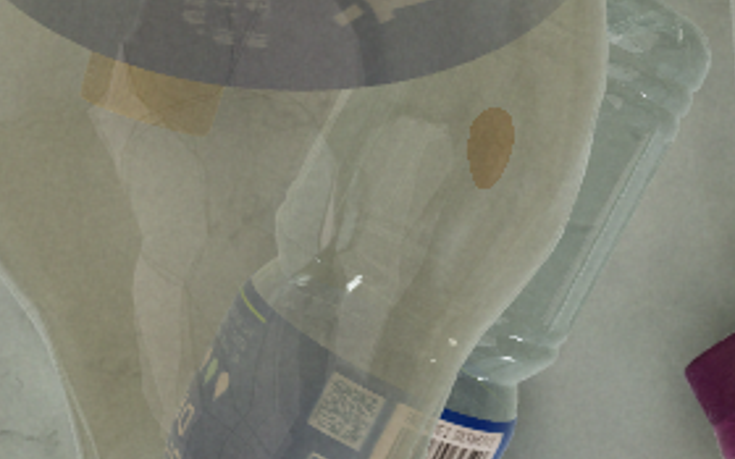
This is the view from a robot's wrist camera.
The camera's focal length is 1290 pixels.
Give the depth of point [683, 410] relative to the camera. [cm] 28.1 centimetres.
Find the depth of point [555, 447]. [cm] 28.9 centimetres.
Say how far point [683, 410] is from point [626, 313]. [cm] 2.4 centimetres.
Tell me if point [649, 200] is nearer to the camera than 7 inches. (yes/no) No.
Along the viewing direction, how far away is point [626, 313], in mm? 284 millimetres.
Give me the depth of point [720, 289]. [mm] 278 millimetres.
